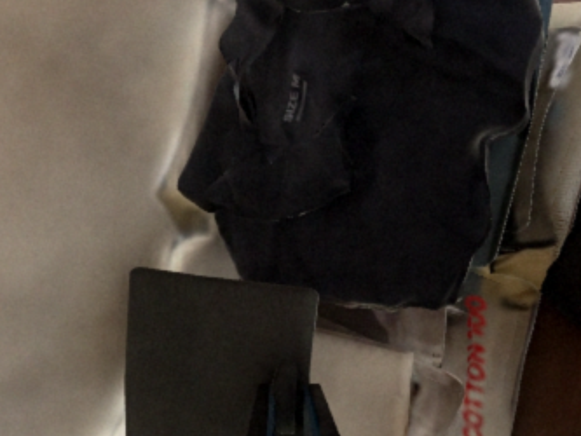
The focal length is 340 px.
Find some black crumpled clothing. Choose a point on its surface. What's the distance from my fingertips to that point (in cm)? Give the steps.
Where the fingertips would meet: at (289, 404), depth ≈ 17.4 cm
Black crumpled clothing: at (388, 136), depth ≈ 20.7 cm
Ahead = object depth - fingertip depth = 20.7 - 17.4 = 3.3 cm
Right of the fingertips ≈ 6.0 cm
Down from the fingertips ≈ -14.4 cm
Straight-line distance = √(ahead² + right² + down²) = √(3.3² + 6.0² + (-14.4)²) = 15.9 cm
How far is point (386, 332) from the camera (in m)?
0.299
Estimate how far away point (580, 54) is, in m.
0.255
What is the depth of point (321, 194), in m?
0.219
